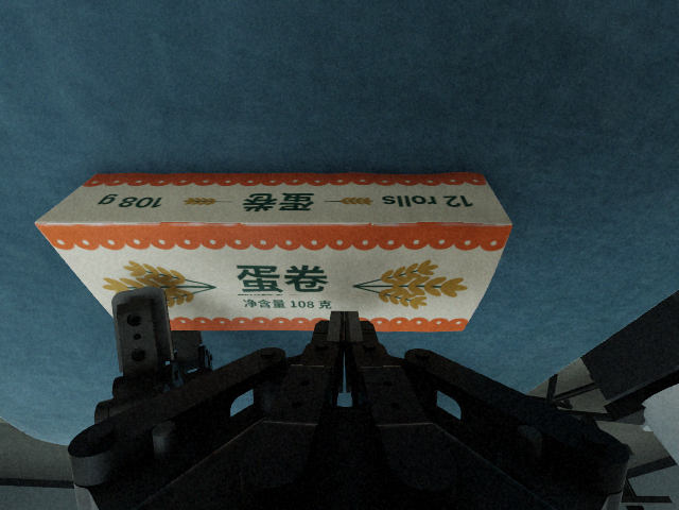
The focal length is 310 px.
What two moves in the plane at right angles to the fingers would put the TCP in line with the spot at x=466, y=292?
6.8 cm right, 1.4 cm up
With a tolerance of 1 cm, is the gripper pointed at the spot at x=377, y=285? True or false?
false
How much should the hand move in the plane normal to the approach direction to point right at the spot at x=92, y=198?
12.9 cm left, 6.6 cm up
What is the depth value of the spot at x=377, y=285?
17.2 cm
Along the approach direction, how far must the gripper still advance to reach the spot at x=92, y=198?
1.8 cm
Determine the axial distance between the fingertips and the spot at x=466, y=292.
2.5 cm
